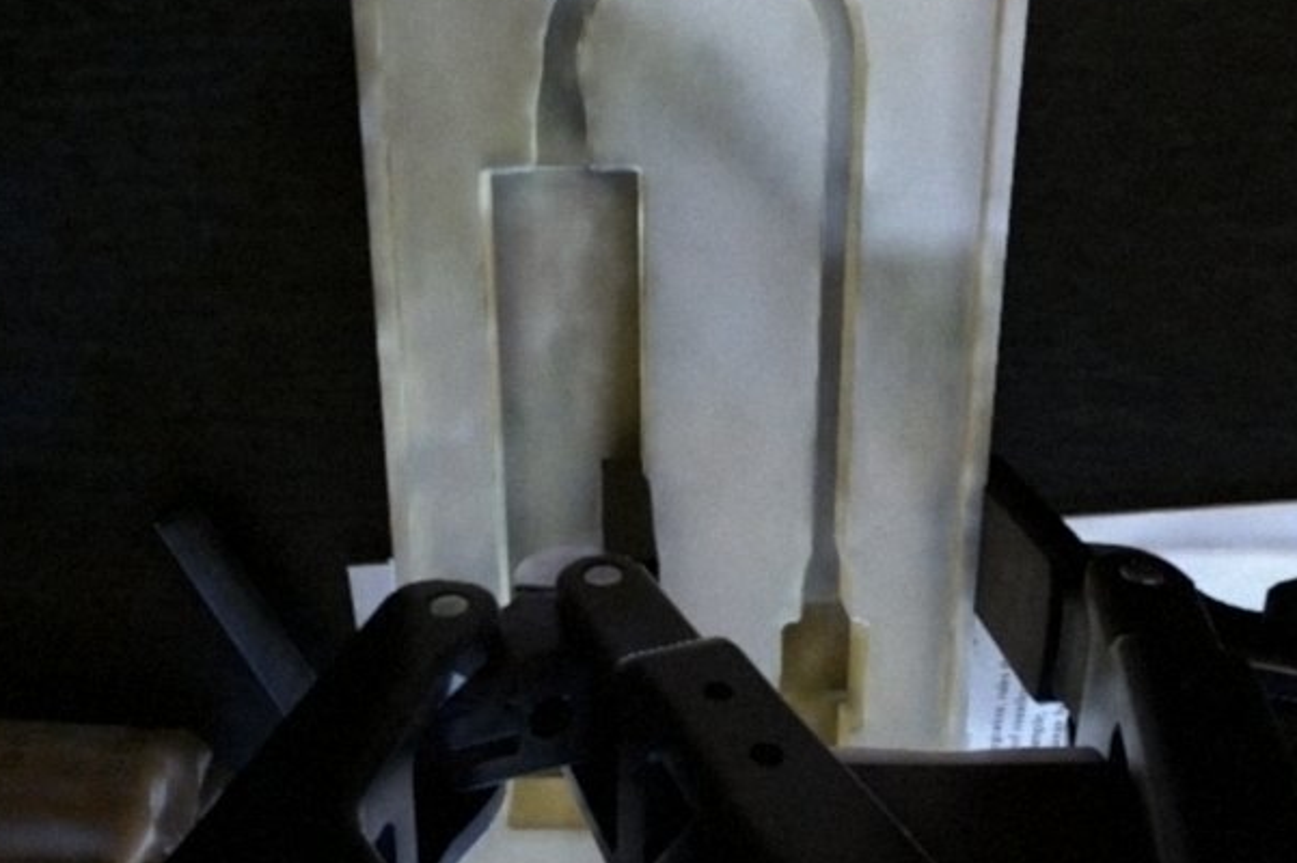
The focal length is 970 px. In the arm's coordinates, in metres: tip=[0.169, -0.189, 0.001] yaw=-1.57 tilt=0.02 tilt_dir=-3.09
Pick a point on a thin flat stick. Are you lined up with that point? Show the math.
Thin flat stick: at (240, 609)
Where the gripper would land: (768, 447)
Offset right in the picture ≈ -0.103 m
Offset up in the picture ≈ -0.029 m
Picture right, in the arm's axes = (cos(yaw), sin(yaw)) = (cos(-1.57), sin(-1.57)) = (0.001, -1.000)
Picture up, in the arm's axes = (-sin(yaw), cos(yaw)) = (1.000, 0.001)
Move = offset right × picture right + offset up × picture up = -0.103 × (0.001, -1.000) + (-0.029) × (1.000, 0.001) = (-0.029, 0.103) m
Goal = tip + move = (0.169, -0.189) + (-0.029, 0.103) = (0.140, -0.086) m
Distance to move = √((-0.029)² + 0.103²) = 0.107 m
Lined up (within 0.02 m)? 0.107 ≥ 0.02, so no
